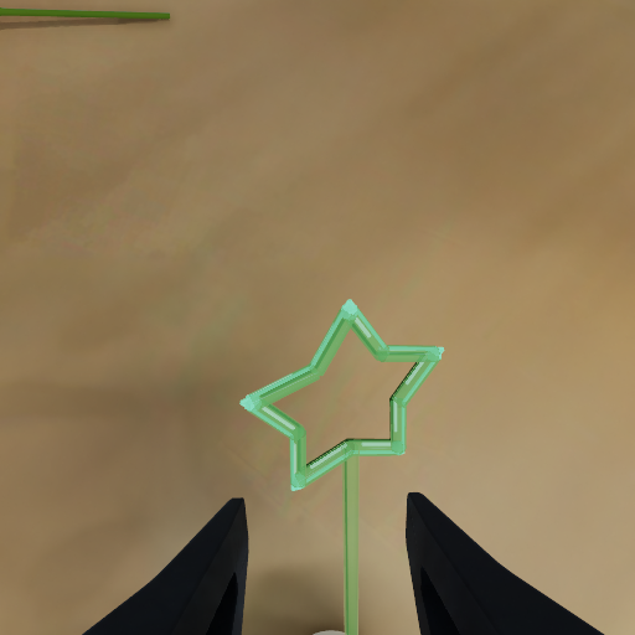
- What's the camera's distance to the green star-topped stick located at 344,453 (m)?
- 0.104 m
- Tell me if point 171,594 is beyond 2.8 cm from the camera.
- yes
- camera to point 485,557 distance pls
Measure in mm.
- 72 mm
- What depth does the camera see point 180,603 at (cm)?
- 6.2 cm
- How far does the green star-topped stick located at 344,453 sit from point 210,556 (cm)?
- 3.8 cm
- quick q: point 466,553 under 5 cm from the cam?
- no
